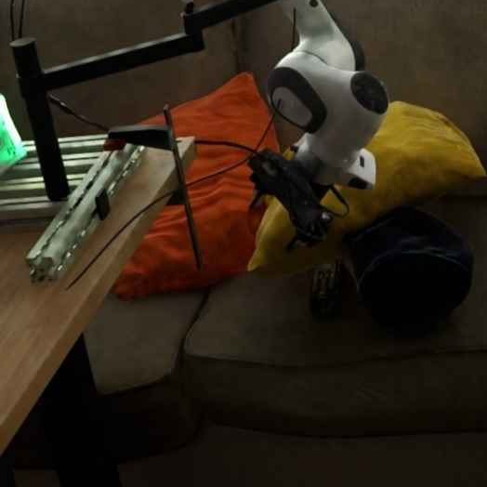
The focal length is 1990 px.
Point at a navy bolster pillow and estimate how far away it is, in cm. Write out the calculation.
Position in the image: (405, 252)
Opposite edges: (358, 293), (467, 239)
Apparent span = √((467 - 358)² + (293 - 239)²) = 122 px
Real span ≈ 19.9 cm
Depth = focal length × real span / apparent span = 1990 × 19.9 / 122 = 324.6 cm
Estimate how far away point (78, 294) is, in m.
2.512
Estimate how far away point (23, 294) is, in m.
2.542
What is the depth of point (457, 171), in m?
3.144
